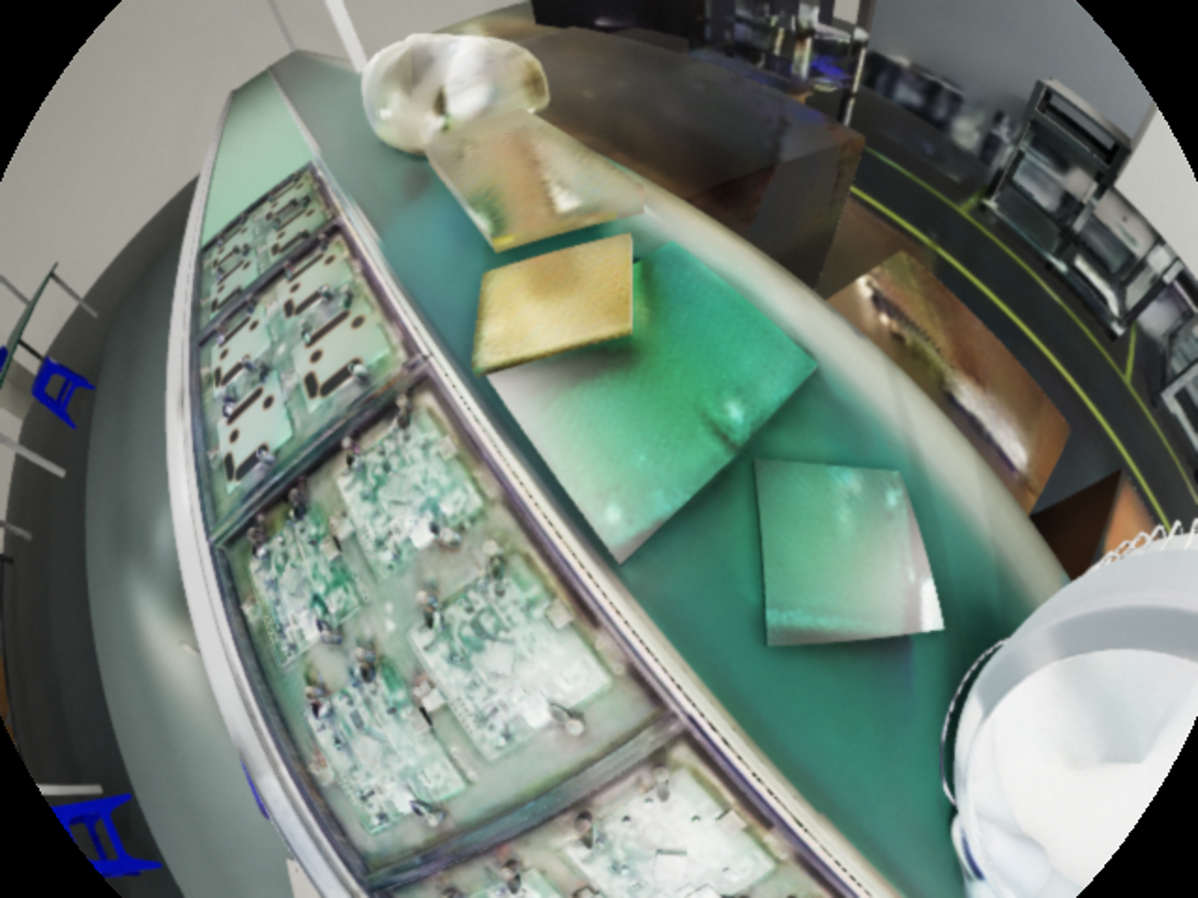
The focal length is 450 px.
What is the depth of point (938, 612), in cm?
22.0
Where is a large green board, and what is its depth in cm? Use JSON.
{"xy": [669, 421], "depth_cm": 28.2}
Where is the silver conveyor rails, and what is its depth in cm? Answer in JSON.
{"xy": [259, 766], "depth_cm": 21.8}
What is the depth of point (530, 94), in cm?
49.0
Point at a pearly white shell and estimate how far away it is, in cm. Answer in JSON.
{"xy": [420, 83], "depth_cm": 42.6}
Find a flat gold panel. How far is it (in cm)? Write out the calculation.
Location: (590, 275)
Opposite edges: (475, 326), (632, 281)
Apparent span = √((632 − 475)² + (326 − 281)²) = 163 px
Physical span ≈ 12.2 cm
Distance from the camera = focal length × physical span / apparent span = 450 × 12.2 / 163 = 33.7 cm
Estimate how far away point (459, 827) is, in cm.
20.8
